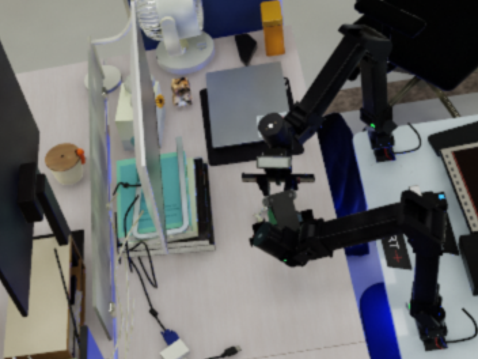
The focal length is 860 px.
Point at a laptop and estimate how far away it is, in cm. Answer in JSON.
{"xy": [228, 105], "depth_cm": 249.0}
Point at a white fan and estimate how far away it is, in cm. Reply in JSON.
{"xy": [186, 40], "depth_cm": 266.3}
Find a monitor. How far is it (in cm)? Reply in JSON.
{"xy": [144, 158], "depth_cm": 177.4}
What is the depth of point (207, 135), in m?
2.459
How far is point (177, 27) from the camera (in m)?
2.466
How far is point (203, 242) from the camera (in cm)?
219.8
